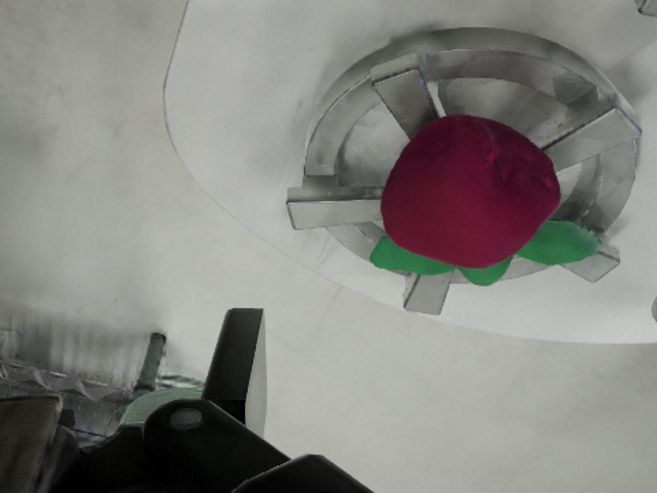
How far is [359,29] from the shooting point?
298 millimetres

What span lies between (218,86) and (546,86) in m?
0.124

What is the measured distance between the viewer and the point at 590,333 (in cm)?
42.1

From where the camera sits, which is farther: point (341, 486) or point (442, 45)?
point (442, 45)

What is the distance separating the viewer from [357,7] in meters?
0.291

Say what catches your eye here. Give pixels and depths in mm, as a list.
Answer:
- pink plush beet (457,171): 249 mm

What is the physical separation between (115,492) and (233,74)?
0.232m

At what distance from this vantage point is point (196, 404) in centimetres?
11.8

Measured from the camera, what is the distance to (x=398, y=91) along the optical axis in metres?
0.284

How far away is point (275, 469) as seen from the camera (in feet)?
0.320

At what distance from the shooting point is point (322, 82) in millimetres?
317

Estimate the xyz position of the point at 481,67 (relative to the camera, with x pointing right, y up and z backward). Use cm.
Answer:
(5.3, 6.2, -29.1)

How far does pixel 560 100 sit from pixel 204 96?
13.5 cm

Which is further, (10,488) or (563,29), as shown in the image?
(563,29)

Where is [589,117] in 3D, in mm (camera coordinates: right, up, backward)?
(90, 45, -288)

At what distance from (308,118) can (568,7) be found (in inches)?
4.17

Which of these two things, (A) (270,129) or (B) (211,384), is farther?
(A) (270,129)

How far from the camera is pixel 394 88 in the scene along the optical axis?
0.928ft
